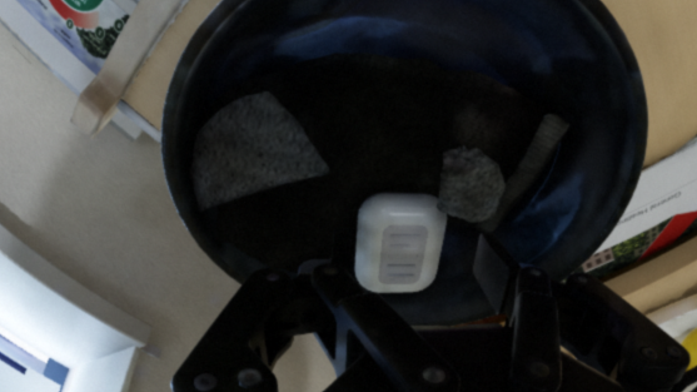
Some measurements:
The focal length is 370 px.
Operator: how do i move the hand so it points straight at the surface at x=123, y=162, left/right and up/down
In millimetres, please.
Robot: Adjust 246 millimeters left and 16 millimeters up.
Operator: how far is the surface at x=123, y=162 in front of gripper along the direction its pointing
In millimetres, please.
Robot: Something like 138 millimeters.
